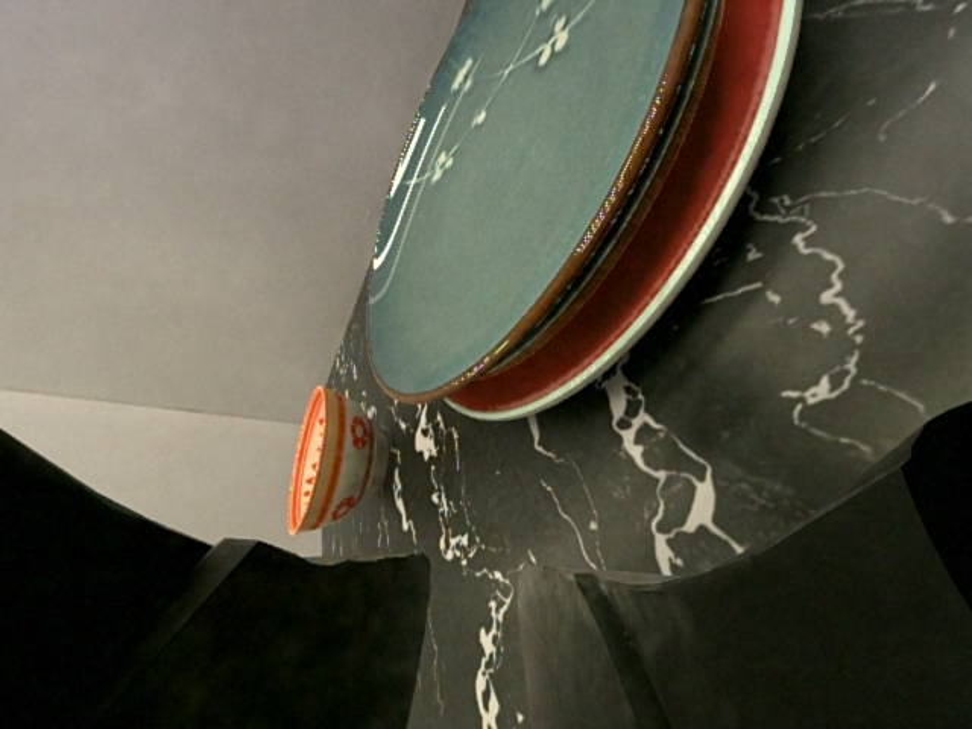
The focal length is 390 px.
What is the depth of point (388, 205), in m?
0.256
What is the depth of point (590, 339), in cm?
13.6
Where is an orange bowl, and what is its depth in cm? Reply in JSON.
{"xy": [337, 477], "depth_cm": 27.2}
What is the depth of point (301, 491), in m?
0.341
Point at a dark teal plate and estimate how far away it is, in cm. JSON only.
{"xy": [480, 222], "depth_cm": 18.0}
